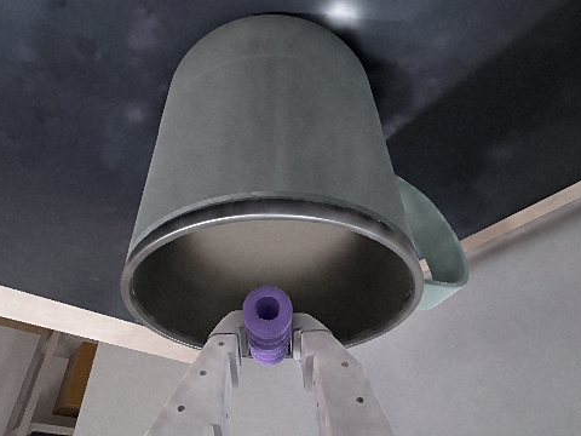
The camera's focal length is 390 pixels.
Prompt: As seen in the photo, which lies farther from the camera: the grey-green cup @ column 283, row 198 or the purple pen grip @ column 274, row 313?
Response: purple pen grip

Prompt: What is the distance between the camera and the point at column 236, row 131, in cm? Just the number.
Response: 10.0

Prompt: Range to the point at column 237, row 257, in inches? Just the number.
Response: 6.6

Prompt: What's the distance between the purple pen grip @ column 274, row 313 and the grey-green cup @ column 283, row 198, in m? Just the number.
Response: 0.039

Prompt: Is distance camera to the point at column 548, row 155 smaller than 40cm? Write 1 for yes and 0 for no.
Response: 1

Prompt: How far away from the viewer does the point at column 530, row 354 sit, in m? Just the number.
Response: 0.218

